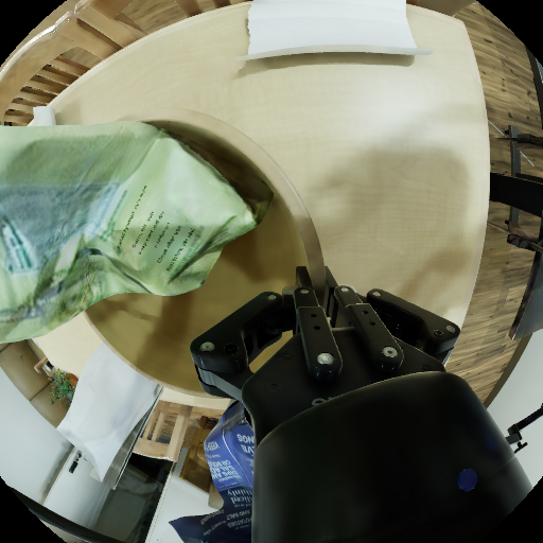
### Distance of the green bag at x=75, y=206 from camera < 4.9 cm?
No

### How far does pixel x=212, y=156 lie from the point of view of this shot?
Looks like 16.4 cm.

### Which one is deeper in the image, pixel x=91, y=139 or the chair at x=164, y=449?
The chair at x=164, y=449 is deeper.

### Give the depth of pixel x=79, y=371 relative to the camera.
About 55.1 cm from the camera.

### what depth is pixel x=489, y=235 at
The depth is 93.1 cm.

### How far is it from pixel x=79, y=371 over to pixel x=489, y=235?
Around 202.6 cm, point to point.

